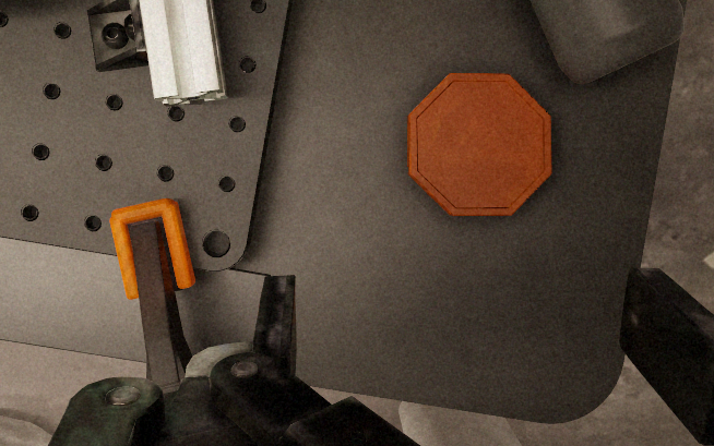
the dark grey rounded block at pixel (601, 12) depth from viewpoint (centimetres) = 26
point (169, 340) range from camera (centimetres) = 25
point (543, 346) depth estimate (centimetres) = 31
est. distance point (543, 346) to point (169, 340) (centimetres) = 17
point (125, 105) depth estimate (centimetres) = 28
depth at point (421, 142) (centimetres) = 30
